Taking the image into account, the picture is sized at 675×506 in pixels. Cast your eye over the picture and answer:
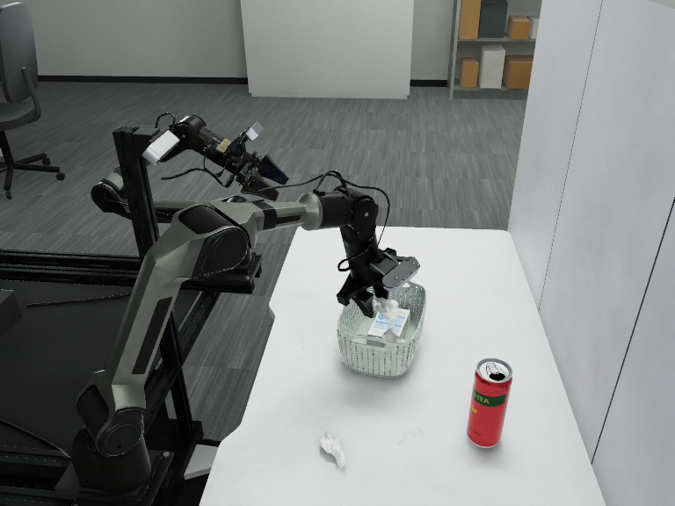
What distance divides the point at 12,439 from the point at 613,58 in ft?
3.778

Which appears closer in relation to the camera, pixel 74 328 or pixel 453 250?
pixel 74 328

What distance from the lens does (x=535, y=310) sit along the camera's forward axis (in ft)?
4.113

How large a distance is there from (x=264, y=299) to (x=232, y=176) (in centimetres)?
147.8

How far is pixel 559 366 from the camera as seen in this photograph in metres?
1.082

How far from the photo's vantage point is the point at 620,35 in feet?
2.766

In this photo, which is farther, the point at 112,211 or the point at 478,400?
the point at 112,211

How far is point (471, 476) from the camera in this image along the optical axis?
0.881 m

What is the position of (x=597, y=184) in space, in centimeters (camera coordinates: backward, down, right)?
(-91.6, -11.0, 41.8)

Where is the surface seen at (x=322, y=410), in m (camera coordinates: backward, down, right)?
(-1.005, 0.279, -0.027)

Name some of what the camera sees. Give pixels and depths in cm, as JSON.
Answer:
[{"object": "red drink can", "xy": [499, 382], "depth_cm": 85.3}, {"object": "larger white crumpled paper", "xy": [384, 308], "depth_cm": 103.6}]

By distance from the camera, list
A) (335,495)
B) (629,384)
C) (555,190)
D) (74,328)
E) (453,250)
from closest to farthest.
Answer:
(629,384) → (335,495) → (555,190) → (74,328) → (453,250)

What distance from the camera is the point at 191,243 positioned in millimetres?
714

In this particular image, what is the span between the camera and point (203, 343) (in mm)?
2346

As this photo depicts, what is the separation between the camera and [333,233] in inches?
62.33

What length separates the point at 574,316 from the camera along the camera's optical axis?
3.300 ft

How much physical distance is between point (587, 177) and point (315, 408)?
0.616 metres

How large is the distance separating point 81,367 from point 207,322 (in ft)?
4.442
